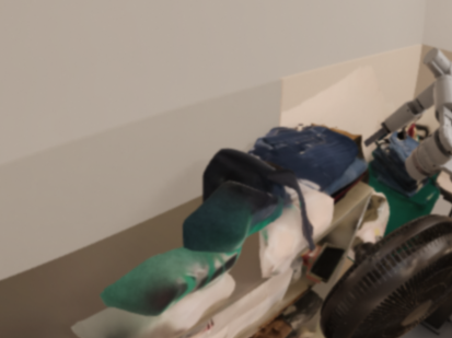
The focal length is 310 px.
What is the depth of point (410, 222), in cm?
58.5
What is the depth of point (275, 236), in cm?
59.8
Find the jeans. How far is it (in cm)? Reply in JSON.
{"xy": [320, 147], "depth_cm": 82.8}
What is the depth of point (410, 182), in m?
1.34
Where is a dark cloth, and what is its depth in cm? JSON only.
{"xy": [255, 207], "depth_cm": 55.7}
